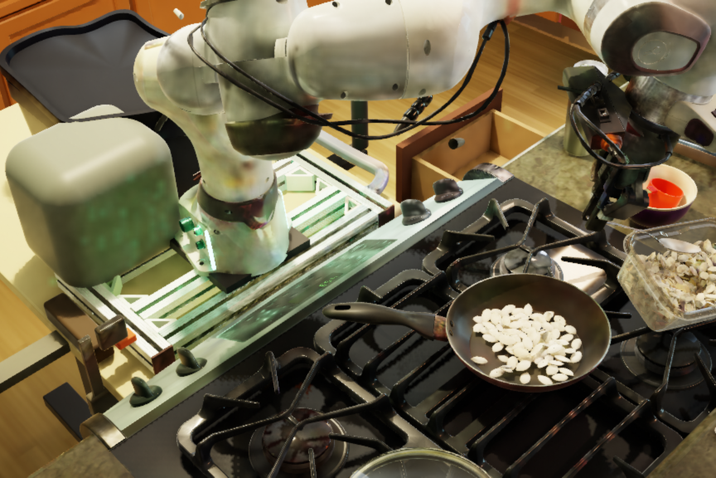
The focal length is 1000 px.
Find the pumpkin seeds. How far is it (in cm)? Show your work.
Position in the image: (505, 332)
Endpoints: (473, 330), (561, 345)
Size in the image = √((561 − 473)² + (345 − 330)²) = 89 px
True size ≈ 11.2 cm
Depth = focal length × true size / size in the image = 1000 × 11.2 / 89 = 125.8 cm
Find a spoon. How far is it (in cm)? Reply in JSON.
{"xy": [676, 248], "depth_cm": 129.3}
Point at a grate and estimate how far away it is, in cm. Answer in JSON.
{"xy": [462, 237], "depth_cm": 145.1}
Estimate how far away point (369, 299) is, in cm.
137.8
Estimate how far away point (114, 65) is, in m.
1.733
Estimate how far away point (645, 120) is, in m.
1.123
